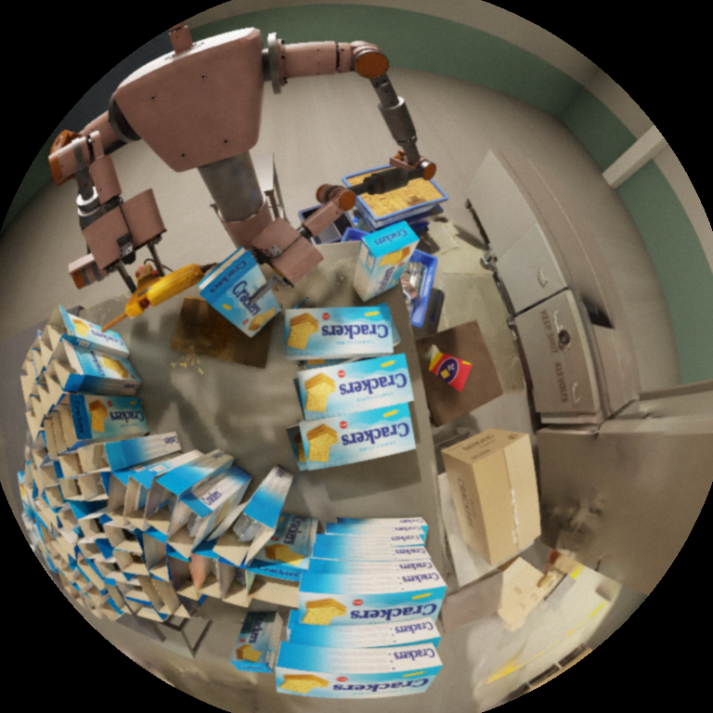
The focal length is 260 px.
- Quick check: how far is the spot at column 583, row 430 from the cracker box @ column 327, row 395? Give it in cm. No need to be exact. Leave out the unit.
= 144
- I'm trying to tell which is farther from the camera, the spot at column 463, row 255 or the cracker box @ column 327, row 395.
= spot at column 463, row 255
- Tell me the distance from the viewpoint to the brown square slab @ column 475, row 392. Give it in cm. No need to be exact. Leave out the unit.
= 93
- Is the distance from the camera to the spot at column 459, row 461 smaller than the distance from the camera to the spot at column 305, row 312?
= no
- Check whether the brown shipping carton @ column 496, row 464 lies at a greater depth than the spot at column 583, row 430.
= no
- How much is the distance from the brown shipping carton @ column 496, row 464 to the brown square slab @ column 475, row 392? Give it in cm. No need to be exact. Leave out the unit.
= 34
